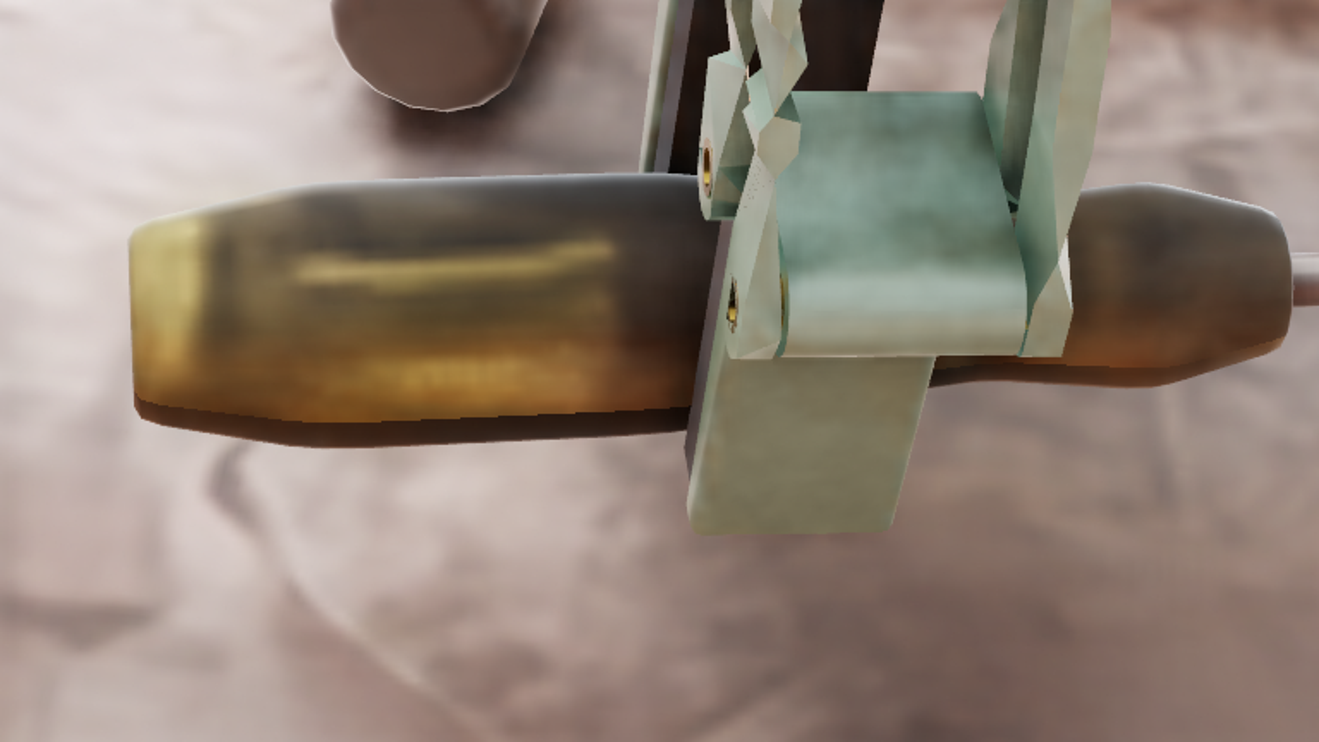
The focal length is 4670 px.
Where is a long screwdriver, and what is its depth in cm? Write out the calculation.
Location: (526, 294)
Edges: (422, 178), (429, 444)
Span in pixels = √((429 − 422)² + (444 − 178)²) = 266 px
Actual span ≈ 2.9 cm
Distance = focal length × actual span ÷ span in pixels = 4670 × 2.9 ÷ 266 = 50.9 cm
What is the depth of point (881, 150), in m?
0.467
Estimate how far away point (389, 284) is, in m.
0.505
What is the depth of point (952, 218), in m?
0.461
